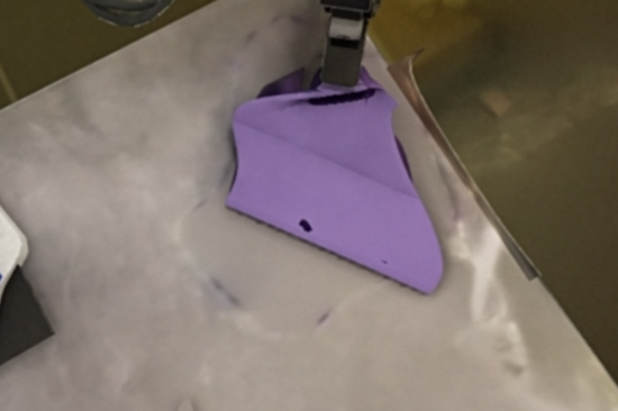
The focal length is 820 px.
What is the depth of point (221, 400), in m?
0.45
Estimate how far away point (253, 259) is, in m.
0.47
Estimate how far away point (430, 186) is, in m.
0.48
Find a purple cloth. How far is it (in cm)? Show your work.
Pixel: (362, 175)
Edge pixels: (316, 243), (384, 89)
Apparent span = √((384 - 316)² + (243 - 89)²) = 168 px
Real span ≈ 9.6 cm
Depth = focal length · real span / apparent span = 820 · 9.6 / 168 = 46.9 cm
